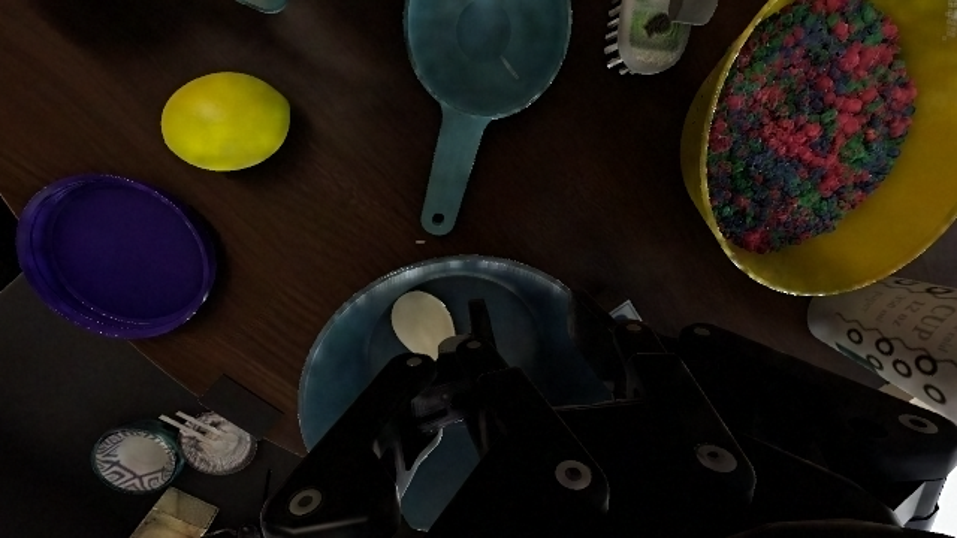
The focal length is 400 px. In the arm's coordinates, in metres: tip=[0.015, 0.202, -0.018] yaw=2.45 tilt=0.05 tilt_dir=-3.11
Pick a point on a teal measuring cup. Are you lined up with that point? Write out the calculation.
Teal measuring cup: at (485, 79)
Spot straight below the gripper: (499, 272)
Error right in the image: about 0.003 m
Error up in the image: about 0.106 m
Image right, in the arm's axes = (cos(yaw), sin(yaw)) = (cos(2.45), sin(2.45)) = (-0.770, 0.638)
Image up, in the arm's axes = (-sin(yaw), cos(yaw)) = (-0.638, -0.770)
Move = error right * image right + error up * image up = 0.003 * (-0.770, 0.638) + 0.106 * (-0.638, -0.770) = (-0.070, -0.080) m
Target = tip + move = (0.015, 0.202) + (-0.070, -0.080) = (-0.055, 0.122) m
Distance to move = sqrt((-0.070)^2 + (-0.080)^2) = 0.106 m
Lined up (within 0.02 m)? 0.106 >= 0.02, so no
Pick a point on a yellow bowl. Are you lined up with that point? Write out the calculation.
Yellow bowl: at (842, 262)
Spot straight below the gripper: (499, 272)
Error right in the image: about 0.211 m
Error up in the image: about -0.012 m (as if seen from straight overhead; perspective puts the point's pixel above the landing spot)
Image right, in the arm's axes = (cos(yaw), sin(yaw)) = (cos(2.45), sin(2.45)) = (-0.770, 0.638)
Image up, in the arm's axes = (-sin(yaw), cos(yaw)) = (-0.638, -0.770)
Move = error right * image right + error up * image up = 0.211 * (-0.770, 0.638) + (-0.012) * (-0.638, -0.770) = (-0.155, 0.144) m
Target = tip + move = (0.015, 0.202) + (-0.155, 0.144) = (-0.140, 0.346) m
Distance to move = sqrt((-0.155)^2 + 0.144^2) = 0.212 m
Lined up (within 0.02 m)? 0.212 >= 0.02, so no
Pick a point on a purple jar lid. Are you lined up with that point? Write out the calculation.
Purple jar lid: at (117, 257)
Spot straight below the gripper: (499, 272)
Error right in the image: about -0.220 m
Error up in the image: about 0.020 m
Image right, in the arm's axes = (cos(yaw), sin(yaw)) = (cos(2.45), sin(2.45)) = (-0.770, 0.638)
Image up, in the arm's axes = (-sin(yaw), cos(yaw)) = (-0.638, -0.770)
Move = error right * image right + error up * image up = -0.220 * (-0.770, 0.638) + 0.020 * (-0.638, -0.770) = (0.157, -0.156) m
Target = tip + move = (0.015, 0.202) + (0.157, -0.156) = (0.172, 0.046) m
Distance to move = sqrt(0.157^2 + (-0.156)^2) = 0.221 m
Lined up (within 0.02 m)? 0.221 >= 0.02, so no
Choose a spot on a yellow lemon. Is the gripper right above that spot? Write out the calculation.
Yellow lemon: at (217, 132)
Spot straight below the gripper: (499, 272)
Error right in the image: about -0.131 m
Error up in the image: about 0.083 m
Image right, in the arm's axes = (cos(yaw), sin(yaw)) = (cos(2.45), sin(2.45)) = (-0.770, 0.638)
Image up, in the arm's axes = (-sin(yaw), cos(yaw)) = (-0.638, -0.770)
Move = error right * image right + error up * image up = -0.131 * (-0.770, 0.638) + 0.083 * (-0.638, -0.770) = (0.048, -0.147) m
Target = tip + move = (0.015, 0.202) + (0.048, -0.147) = (0.063, 0.055) m
Distance to move = sqrt(0.048^2 + (-0.147)^2) = 0.155 m
Lined up (within 0.02 m)? 0.155 >= 0.02, so no
